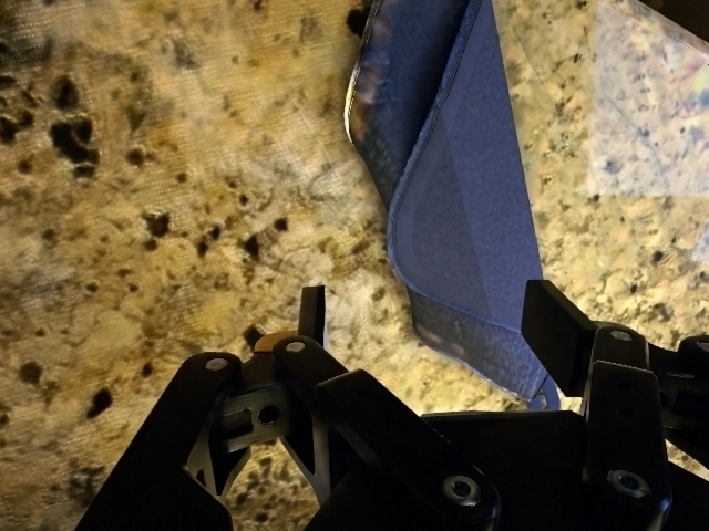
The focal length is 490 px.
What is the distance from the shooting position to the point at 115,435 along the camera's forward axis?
260 mm

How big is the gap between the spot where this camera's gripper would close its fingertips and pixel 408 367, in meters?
0.13

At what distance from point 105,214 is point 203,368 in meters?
0.15

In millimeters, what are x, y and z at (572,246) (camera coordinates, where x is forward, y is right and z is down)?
(301, 135, -12)

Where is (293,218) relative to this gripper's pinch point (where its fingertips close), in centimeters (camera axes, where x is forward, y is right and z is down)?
(7.5, -5.5, -3.6)

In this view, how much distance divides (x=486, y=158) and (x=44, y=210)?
21.3cm

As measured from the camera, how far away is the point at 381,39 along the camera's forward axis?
0.23 m

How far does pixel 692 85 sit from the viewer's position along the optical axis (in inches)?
11.32

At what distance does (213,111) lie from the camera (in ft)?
0.73

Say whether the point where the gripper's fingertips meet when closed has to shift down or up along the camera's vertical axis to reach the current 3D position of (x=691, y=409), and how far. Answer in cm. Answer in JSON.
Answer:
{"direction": "down", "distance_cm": 2.4}

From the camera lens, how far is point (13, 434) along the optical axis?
245 mm

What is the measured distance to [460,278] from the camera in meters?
0.27

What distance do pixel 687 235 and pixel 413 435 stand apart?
324 millimetres

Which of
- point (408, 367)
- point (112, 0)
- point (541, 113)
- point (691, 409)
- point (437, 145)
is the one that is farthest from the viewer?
point (408, 367)

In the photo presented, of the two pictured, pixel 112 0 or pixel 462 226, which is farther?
pixel 462 226

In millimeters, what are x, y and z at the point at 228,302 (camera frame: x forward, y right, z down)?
(253, -66, 19)

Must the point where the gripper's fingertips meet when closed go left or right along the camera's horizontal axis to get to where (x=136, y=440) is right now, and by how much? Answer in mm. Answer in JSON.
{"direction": "left", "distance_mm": 64}

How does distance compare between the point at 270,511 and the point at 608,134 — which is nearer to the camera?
the point at 608,134

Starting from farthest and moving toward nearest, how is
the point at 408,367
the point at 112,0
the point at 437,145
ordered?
the point at 408,367
the point at 437,145
the point at 112,0

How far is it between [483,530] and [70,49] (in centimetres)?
22.8

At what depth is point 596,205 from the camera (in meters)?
0.30

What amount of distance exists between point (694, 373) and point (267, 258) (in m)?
0.19

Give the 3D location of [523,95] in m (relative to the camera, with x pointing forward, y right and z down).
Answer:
(0.261, 0.091, -0.091)

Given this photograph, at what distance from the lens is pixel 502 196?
26.5 centimetres

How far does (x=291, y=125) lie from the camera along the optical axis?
23.4 centimetres

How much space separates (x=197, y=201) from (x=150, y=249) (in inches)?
1.29
